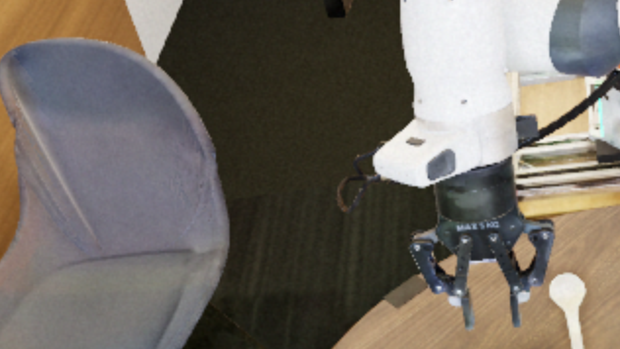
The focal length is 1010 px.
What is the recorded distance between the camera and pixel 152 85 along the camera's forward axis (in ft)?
7.91

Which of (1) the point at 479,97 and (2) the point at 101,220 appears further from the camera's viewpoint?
(2) the point at 101,220

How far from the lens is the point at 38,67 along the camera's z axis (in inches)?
99.59

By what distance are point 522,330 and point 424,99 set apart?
315 mm

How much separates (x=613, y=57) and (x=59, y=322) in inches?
65.12

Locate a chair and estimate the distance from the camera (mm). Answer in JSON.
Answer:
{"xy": [85, 265], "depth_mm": 2398}

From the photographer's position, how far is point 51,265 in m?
2.39

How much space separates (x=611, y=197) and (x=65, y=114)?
1.50 metres

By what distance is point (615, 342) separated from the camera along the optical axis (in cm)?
100.0

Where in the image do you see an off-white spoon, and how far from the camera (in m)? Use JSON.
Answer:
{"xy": [564, 287], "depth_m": 1.074}

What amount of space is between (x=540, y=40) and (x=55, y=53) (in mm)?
1839

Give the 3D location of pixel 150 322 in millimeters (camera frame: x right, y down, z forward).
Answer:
(-337, 314, 2158)

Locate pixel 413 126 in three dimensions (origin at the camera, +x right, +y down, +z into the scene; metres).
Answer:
(0.092, -0.043, 0.899)

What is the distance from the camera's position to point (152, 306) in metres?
2.21

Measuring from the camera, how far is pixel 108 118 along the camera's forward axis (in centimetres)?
252.1

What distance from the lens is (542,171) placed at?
155.0cm

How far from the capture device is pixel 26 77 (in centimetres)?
253.3
